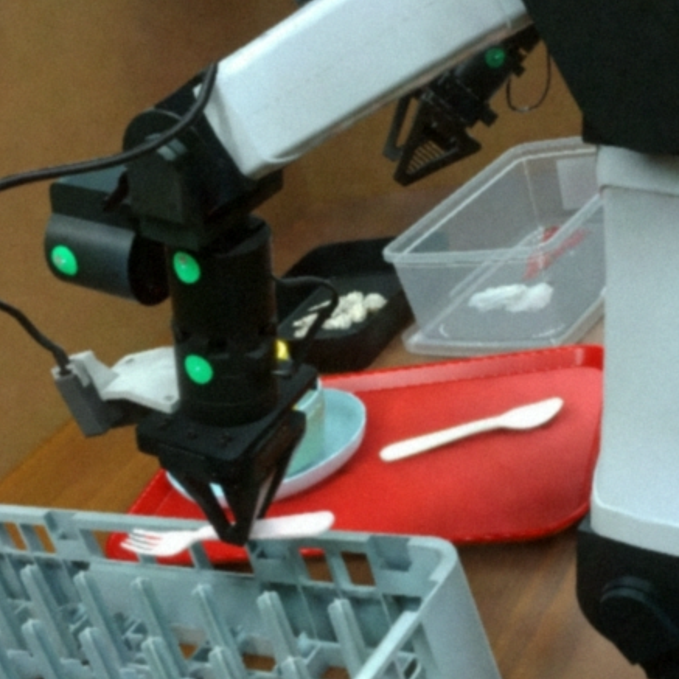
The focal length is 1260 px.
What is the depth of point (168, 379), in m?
0.72
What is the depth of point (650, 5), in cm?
43.7
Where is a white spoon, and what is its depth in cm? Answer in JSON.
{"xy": [535, 410], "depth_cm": 106.8}
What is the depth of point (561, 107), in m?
1.63
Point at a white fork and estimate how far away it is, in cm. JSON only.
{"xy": [311, 529], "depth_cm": 73.6}
